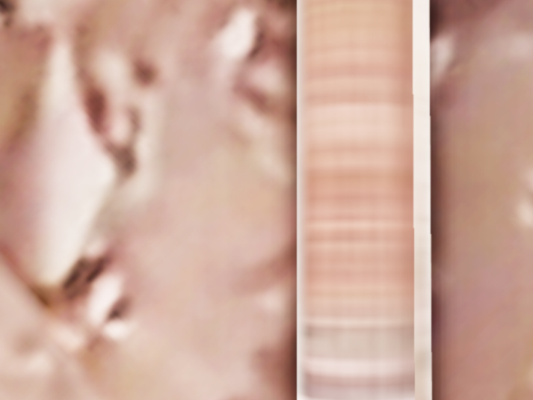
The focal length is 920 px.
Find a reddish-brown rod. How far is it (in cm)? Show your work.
Pixel: (377, 176)
Edges: (296, 215), (430, 215)
Size in pixels = 430 - 296 = 134 px
Physical size ≈ 2.1 cm
Distance = focal length · physical size / size in pixels = 920 · 2.1 / 134 = 14.4 cm
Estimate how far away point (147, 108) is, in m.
0.162
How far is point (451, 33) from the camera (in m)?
0.162
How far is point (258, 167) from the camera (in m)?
0.161
